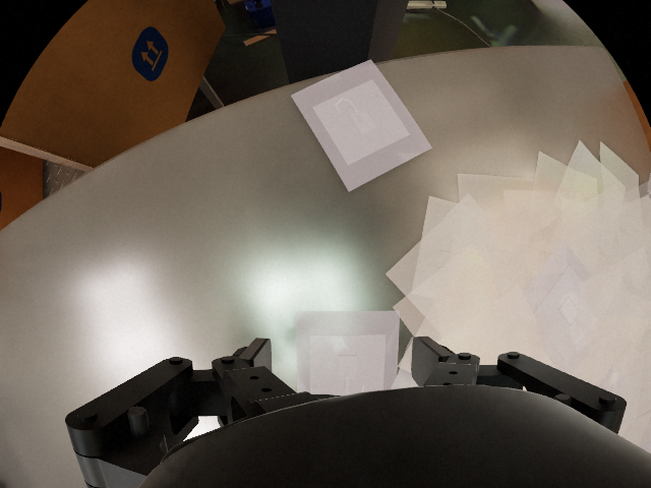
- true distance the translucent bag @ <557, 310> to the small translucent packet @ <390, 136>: 13.3 centimetres.
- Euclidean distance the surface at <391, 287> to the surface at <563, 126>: 16.8 centimetres.
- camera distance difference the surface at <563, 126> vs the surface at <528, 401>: 14.3 centimetres.
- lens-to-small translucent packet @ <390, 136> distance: 16.1 centimetres.
